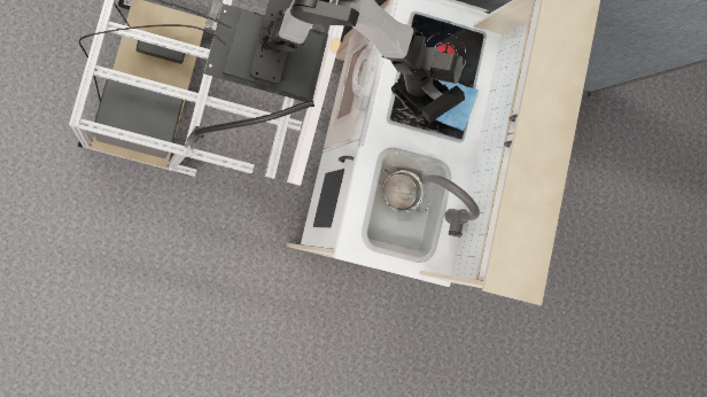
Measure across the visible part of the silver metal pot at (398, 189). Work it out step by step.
Real size: about 10.2 cm
Edge pixels: (403, 169), (403, 212)
Size in pixels = 212 - 169 = 43 px
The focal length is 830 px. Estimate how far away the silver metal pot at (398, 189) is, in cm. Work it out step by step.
Depth = focal length * real size / size in pixels = 830 * 10.2 / 43 = 196.9 cm
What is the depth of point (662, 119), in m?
2.752
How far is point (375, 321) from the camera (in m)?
2.520
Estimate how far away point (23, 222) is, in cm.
238.5
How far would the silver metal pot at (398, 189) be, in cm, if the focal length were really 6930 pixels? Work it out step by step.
Depth = focal length * real size / size in pixels = 6930 * 10.2 / 43 = 1643.9 cm
